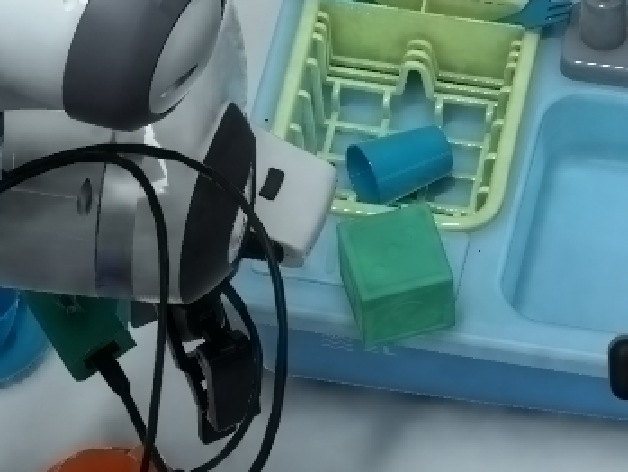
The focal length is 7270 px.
[INFO] lens-to-blue cup @ (416, 157) distance (feet): 13.9
[INFO] point (56, 76)/point (67, 454) farther from lens: point (67, 454)
[INFO] estimated depth of point (13, 364) (feet): 13.9
[INFO] 3D dist point (42, 308) to the blue cup @ (416, 157) (feet): 1.3
[INFO] point (409, 390) distance from viewpoint (feet): 13.9
